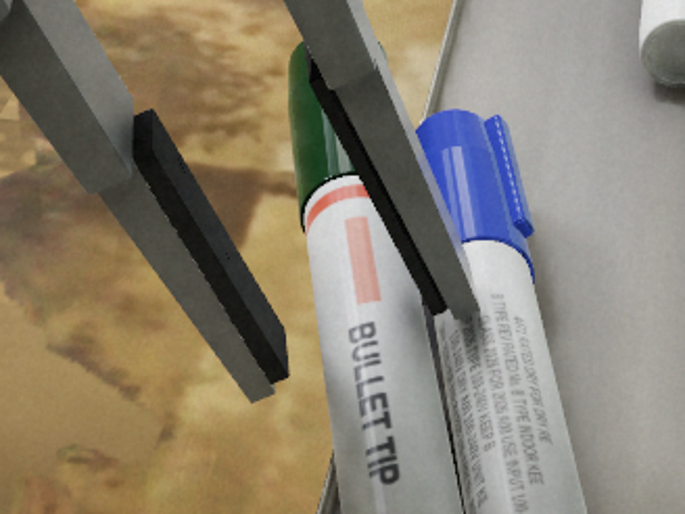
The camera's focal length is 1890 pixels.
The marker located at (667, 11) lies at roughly 36.4 centimeters from the camera.
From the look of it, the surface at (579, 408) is 29.1 centimeters from the camera.
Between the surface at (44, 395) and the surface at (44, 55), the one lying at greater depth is the surface at (44, 395).
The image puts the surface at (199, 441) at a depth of 152.5 centimeters.
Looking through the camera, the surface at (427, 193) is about 26.5 centimeters away.
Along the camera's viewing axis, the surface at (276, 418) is 154.9 centimeters out.
